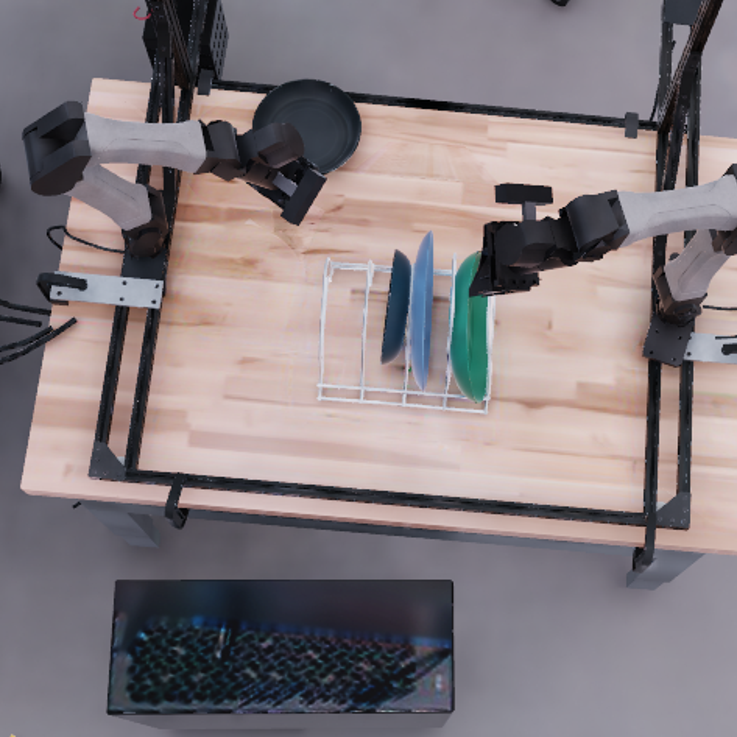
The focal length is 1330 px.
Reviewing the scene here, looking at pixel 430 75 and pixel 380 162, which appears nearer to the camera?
pixel 380 162

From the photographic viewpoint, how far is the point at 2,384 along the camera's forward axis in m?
3.114

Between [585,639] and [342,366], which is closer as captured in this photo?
[342,366]

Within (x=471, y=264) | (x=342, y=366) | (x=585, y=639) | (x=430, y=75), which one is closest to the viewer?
(x=471, y=264)

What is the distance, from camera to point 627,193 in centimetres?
178.8

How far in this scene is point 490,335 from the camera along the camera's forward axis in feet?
6.813

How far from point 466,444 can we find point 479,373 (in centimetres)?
12.5

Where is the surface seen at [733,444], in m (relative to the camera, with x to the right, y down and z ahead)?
(0.618, 0.129, 2.217)

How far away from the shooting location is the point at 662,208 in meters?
1.789

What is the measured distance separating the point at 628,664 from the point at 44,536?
52.22 inches

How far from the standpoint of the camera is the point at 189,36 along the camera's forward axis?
96.66 inches

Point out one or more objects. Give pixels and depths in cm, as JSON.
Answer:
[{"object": "dark blue plate", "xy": [393, 321], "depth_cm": 211.4}, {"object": "computer", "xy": [281, 652], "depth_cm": 236.0}, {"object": "white wire dish rack", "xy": [491, 321], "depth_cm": 209.2}]

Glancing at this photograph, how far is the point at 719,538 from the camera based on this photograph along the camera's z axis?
2.168m

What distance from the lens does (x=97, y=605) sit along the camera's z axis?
2.953 m

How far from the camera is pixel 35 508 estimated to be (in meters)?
3.023

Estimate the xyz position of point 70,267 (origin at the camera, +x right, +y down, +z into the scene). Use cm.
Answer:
(-51.3, -17.5, 234.0)

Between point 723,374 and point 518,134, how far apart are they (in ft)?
1.874

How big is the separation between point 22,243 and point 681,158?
1.621 meters
